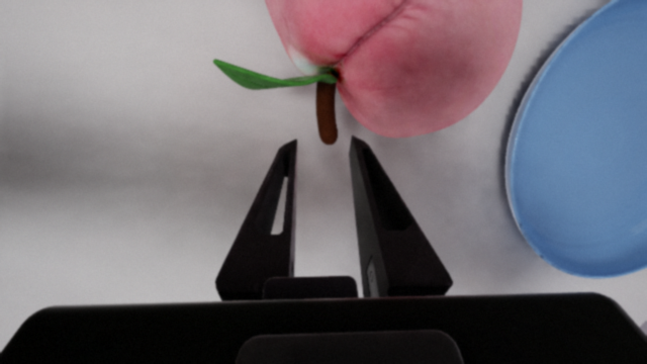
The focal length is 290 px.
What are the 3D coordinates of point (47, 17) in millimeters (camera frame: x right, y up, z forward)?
(-143, 85, 150)

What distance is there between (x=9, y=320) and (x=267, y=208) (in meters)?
0.22

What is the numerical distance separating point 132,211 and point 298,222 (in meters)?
0.10

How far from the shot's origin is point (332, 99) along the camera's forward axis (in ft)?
0.43

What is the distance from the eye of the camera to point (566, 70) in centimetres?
20.0

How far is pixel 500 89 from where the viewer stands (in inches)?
7.85

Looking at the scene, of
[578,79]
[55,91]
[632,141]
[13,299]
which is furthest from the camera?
[632,141]

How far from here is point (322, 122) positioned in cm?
13.1

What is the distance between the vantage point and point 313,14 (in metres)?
0.11

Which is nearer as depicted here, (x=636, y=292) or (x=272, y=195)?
(x=272, y=195)

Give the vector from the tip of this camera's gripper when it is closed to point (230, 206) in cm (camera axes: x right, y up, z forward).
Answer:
(-6.0, -3.2, 6.4)

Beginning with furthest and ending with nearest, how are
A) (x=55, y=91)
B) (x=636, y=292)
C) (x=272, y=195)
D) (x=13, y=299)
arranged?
(x=636, y=292), (x=13, y=299), (x=55, y=91), (x=272, y=195)

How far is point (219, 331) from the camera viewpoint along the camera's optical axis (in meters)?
0.05

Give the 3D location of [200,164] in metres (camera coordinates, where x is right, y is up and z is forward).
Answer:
(-0.076, 0.011, 0.180)

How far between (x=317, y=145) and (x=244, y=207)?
6.4cm

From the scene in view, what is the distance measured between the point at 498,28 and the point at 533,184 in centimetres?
15.6

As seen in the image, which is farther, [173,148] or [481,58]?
[173,148]

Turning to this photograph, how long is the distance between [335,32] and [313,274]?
6.37 inches

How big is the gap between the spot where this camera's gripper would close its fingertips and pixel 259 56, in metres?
0.08

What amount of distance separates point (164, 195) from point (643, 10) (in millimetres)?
331

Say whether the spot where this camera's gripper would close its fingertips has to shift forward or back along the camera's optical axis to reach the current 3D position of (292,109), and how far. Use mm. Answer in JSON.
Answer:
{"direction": "forward", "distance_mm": 55}

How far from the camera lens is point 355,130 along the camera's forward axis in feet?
0.62

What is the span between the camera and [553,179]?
0.724ft

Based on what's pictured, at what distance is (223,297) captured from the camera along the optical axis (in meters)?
0.07

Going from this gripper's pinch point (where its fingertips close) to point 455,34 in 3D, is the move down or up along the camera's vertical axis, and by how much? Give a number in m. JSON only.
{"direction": "up", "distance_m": 0.035}

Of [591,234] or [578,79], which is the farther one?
[591,234]

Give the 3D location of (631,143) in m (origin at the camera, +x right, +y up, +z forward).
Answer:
(0.237, 0.030, 0.224)
